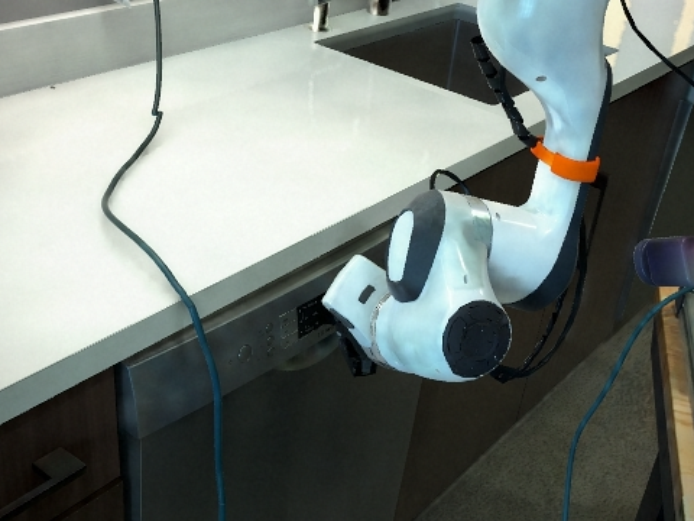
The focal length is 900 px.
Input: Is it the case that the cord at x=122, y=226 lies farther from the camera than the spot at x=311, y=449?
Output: No
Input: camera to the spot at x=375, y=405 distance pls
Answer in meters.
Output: About 1.39 m
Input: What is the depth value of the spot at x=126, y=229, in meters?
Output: About 1.01 m
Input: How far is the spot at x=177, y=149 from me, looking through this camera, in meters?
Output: About 1.26 m
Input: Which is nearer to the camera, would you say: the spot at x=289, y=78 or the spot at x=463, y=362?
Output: The spot at x=463, y=362
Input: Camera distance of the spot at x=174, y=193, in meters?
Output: About 1.15 m
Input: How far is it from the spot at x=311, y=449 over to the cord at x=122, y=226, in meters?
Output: About 0.45 m
